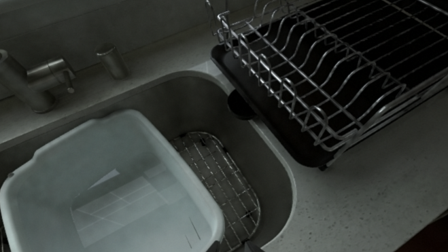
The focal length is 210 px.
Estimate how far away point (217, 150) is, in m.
0.631
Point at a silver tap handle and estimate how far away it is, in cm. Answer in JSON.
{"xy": [56, 65], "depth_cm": 39.8}
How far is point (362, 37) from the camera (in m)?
0.442
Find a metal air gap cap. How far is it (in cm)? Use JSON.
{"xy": [111, 58], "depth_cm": 42.9}
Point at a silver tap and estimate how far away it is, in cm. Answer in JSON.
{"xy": [29, 80], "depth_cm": 38.8}
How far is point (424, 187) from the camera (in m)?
0.341
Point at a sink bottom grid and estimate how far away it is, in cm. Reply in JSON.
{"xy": [202, 140], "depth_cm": 64.8}
